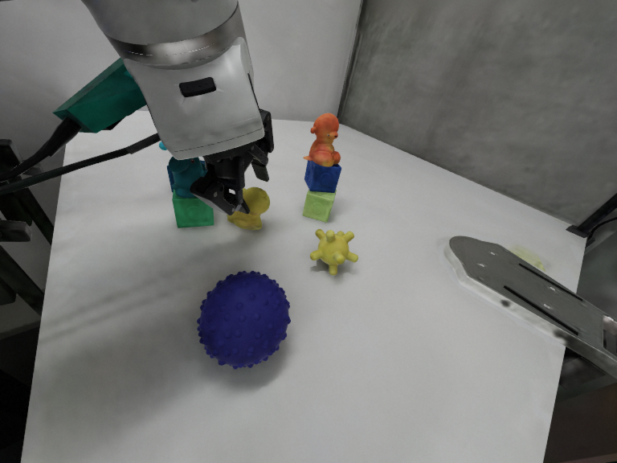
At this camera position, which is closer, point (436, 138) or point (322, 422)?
point (322, 422)

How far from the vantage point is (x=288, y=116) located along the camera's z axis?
1.15 meters

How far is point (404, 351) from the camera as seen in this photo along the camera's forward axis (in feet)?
0.84

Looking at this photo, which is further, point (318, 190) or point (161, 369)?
point (318, 190)

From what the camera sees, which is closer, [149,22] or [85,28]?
[149,22]

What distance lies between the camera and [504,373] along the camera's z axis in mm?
261

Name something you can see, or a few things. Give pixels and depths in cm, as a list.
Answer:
- yellow knobbed toy (333,243): 31.3 cm
- orange toy (318,149): 38.6 cm
- purple ball (247,323): 17.2 cm
- light green cube (314,205): 42.6 cm
- blue cube (330,174): 41.0 cm
- grey metal plate (494,284): 35.6 cm

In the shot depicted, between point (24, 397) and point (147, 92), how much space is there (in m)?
0.77

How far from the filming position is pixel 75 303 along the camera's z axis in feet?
0.75

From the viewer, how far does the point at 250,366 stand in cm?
18.6

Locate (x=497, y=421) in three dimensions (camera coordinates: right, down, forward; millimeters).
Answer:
(191, 192, 218)

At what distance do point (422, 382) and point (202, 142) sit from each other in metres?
0.31

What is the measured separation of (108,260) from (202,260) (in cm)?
11.1

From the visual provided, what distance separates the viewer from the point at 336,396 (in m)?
0.21

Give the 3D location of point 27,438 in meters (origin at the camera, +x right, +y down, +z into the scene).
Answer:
(-0.199, 0.147, 0.153)

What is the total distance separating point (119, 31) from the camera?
0.12 meters

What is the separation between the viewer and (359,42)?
3.810 ft

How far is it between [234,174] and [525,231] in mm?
785
